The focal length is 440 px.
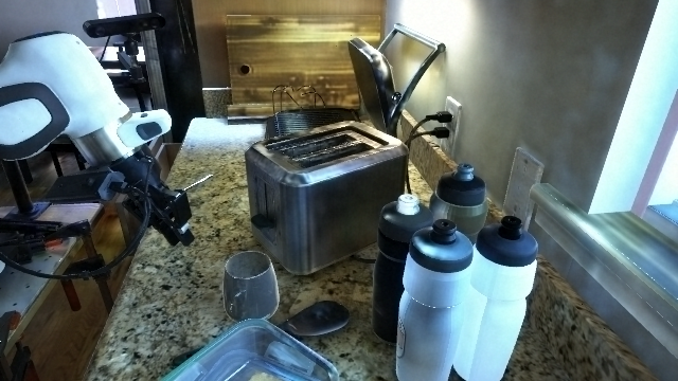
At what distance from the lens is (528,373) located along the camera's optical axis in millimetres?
583

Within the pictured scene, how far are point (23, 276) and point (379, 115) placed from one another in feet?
2.72

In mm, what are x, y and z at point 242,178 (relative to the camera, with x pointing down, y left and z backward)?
(-30, 240, -1079)

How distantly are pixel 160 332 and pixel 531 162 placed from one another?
604 mm

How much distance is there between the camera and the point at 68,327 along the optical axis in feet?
6.04

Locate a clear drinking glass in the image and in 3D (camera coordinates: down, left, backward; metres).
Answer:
(250,278), at (0.123, 0.123, -0.608)

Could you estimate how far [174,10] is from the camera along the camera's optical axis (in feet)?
4.39

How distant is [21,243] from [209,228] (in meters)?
0.40

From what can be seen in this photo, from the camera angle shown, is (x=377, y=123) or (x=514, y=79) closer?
(x=514, y=79)

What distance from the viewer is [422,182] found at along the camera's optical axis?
1076 millimetres

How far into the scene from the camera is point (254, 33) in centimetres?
136.0

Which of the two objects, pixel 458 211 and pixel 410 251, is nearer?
pixel 410 251

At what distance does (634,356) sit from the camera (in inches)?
19.20

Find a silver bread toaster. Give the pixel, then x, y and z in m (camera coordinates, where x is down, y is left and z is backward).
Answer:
(313, 227), at (0.058, 0.041, -0.694)

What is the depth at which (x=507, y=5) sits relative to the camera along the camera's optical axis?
0.71 meters

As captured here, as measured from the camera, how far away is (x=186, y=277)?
743 mm

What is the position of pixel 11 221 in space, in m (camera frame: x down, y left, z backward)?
(0.071, 0.747, -0.993)

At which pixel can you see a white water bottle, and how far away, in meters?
(434, 293), 0.464 meters

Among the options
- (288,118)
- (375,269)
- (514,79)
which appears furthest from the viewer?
(288,118)

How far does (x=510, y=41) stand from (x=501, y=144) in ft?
0.55
